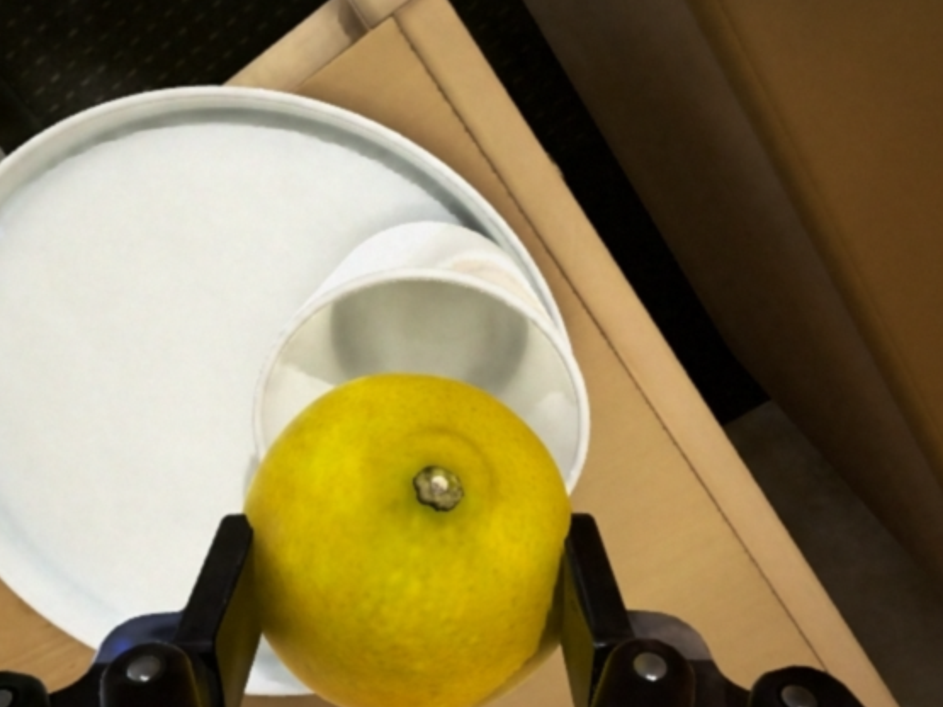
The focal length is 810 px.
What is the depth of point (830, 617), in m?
0.367
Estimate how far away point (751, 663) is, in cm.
38.1
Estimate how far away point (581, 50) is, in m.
0.686
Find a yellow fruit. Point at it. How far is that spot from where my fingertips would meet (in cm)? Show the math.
Where the fingertips would meet: pixel (409, 538), depth ~ 16.3 cm
Yellow fruit: pixel (388, 500), depth ~ 13.1 cm
Forward = object depth - fingertip depth = 13.1 - 16.3 = -3.2 cm
Right of the fingertips ~ -0.3 cm
Down from the fingertips ~ -1.4 cm
Distance = sqrt(forward**2 + right**2 + down**2) = sqrt((-3.2)**2 + (-0.3)**2 + (-1.4)**2) = 3.5 cm
